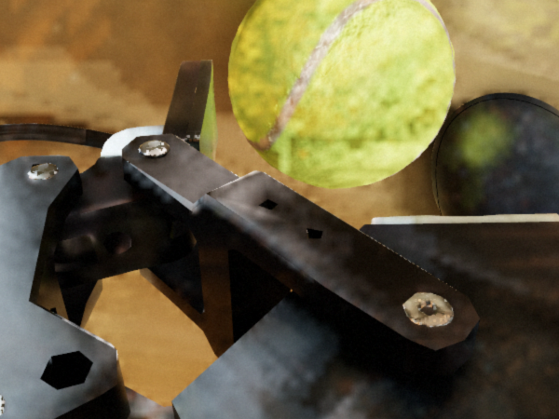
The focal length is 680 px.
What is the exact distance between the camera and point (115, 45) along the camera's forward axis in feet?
0.704

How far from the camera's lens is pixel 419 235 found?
101 mm

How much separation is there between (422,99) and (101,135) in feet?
0.385

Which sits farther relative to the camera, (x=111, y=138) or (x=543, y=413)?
(x=111, y=138)

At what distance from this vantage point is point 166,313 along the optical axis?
32.4 cm

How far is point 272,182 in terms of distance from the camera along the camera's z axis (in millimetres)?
99

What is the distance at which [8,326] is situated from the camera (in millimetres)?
82

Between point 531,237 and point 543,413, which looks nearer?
point 543,413

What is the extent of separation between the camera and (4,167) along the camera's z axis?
111 mm

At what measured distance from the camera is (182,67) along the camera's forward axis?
148 mm

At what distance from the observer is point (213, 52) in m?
0.219

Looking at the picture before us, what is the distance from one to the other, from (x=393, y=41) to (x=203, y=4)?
0.234 feet

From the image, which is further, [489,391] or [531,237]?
[531,237]

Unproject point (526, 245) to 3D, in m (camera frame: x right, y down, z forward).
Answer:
(0.035, 0.005, 0.098)

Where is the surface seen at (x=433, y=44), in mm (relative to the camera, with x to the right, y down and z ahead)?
(38, -41, 168)

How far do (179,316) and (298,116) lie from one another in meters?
0.184

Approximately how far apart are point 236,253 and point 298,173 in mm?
86

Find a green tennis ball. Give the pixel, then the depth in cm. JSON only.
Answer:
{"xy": [330, 92], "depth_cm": 16.1}
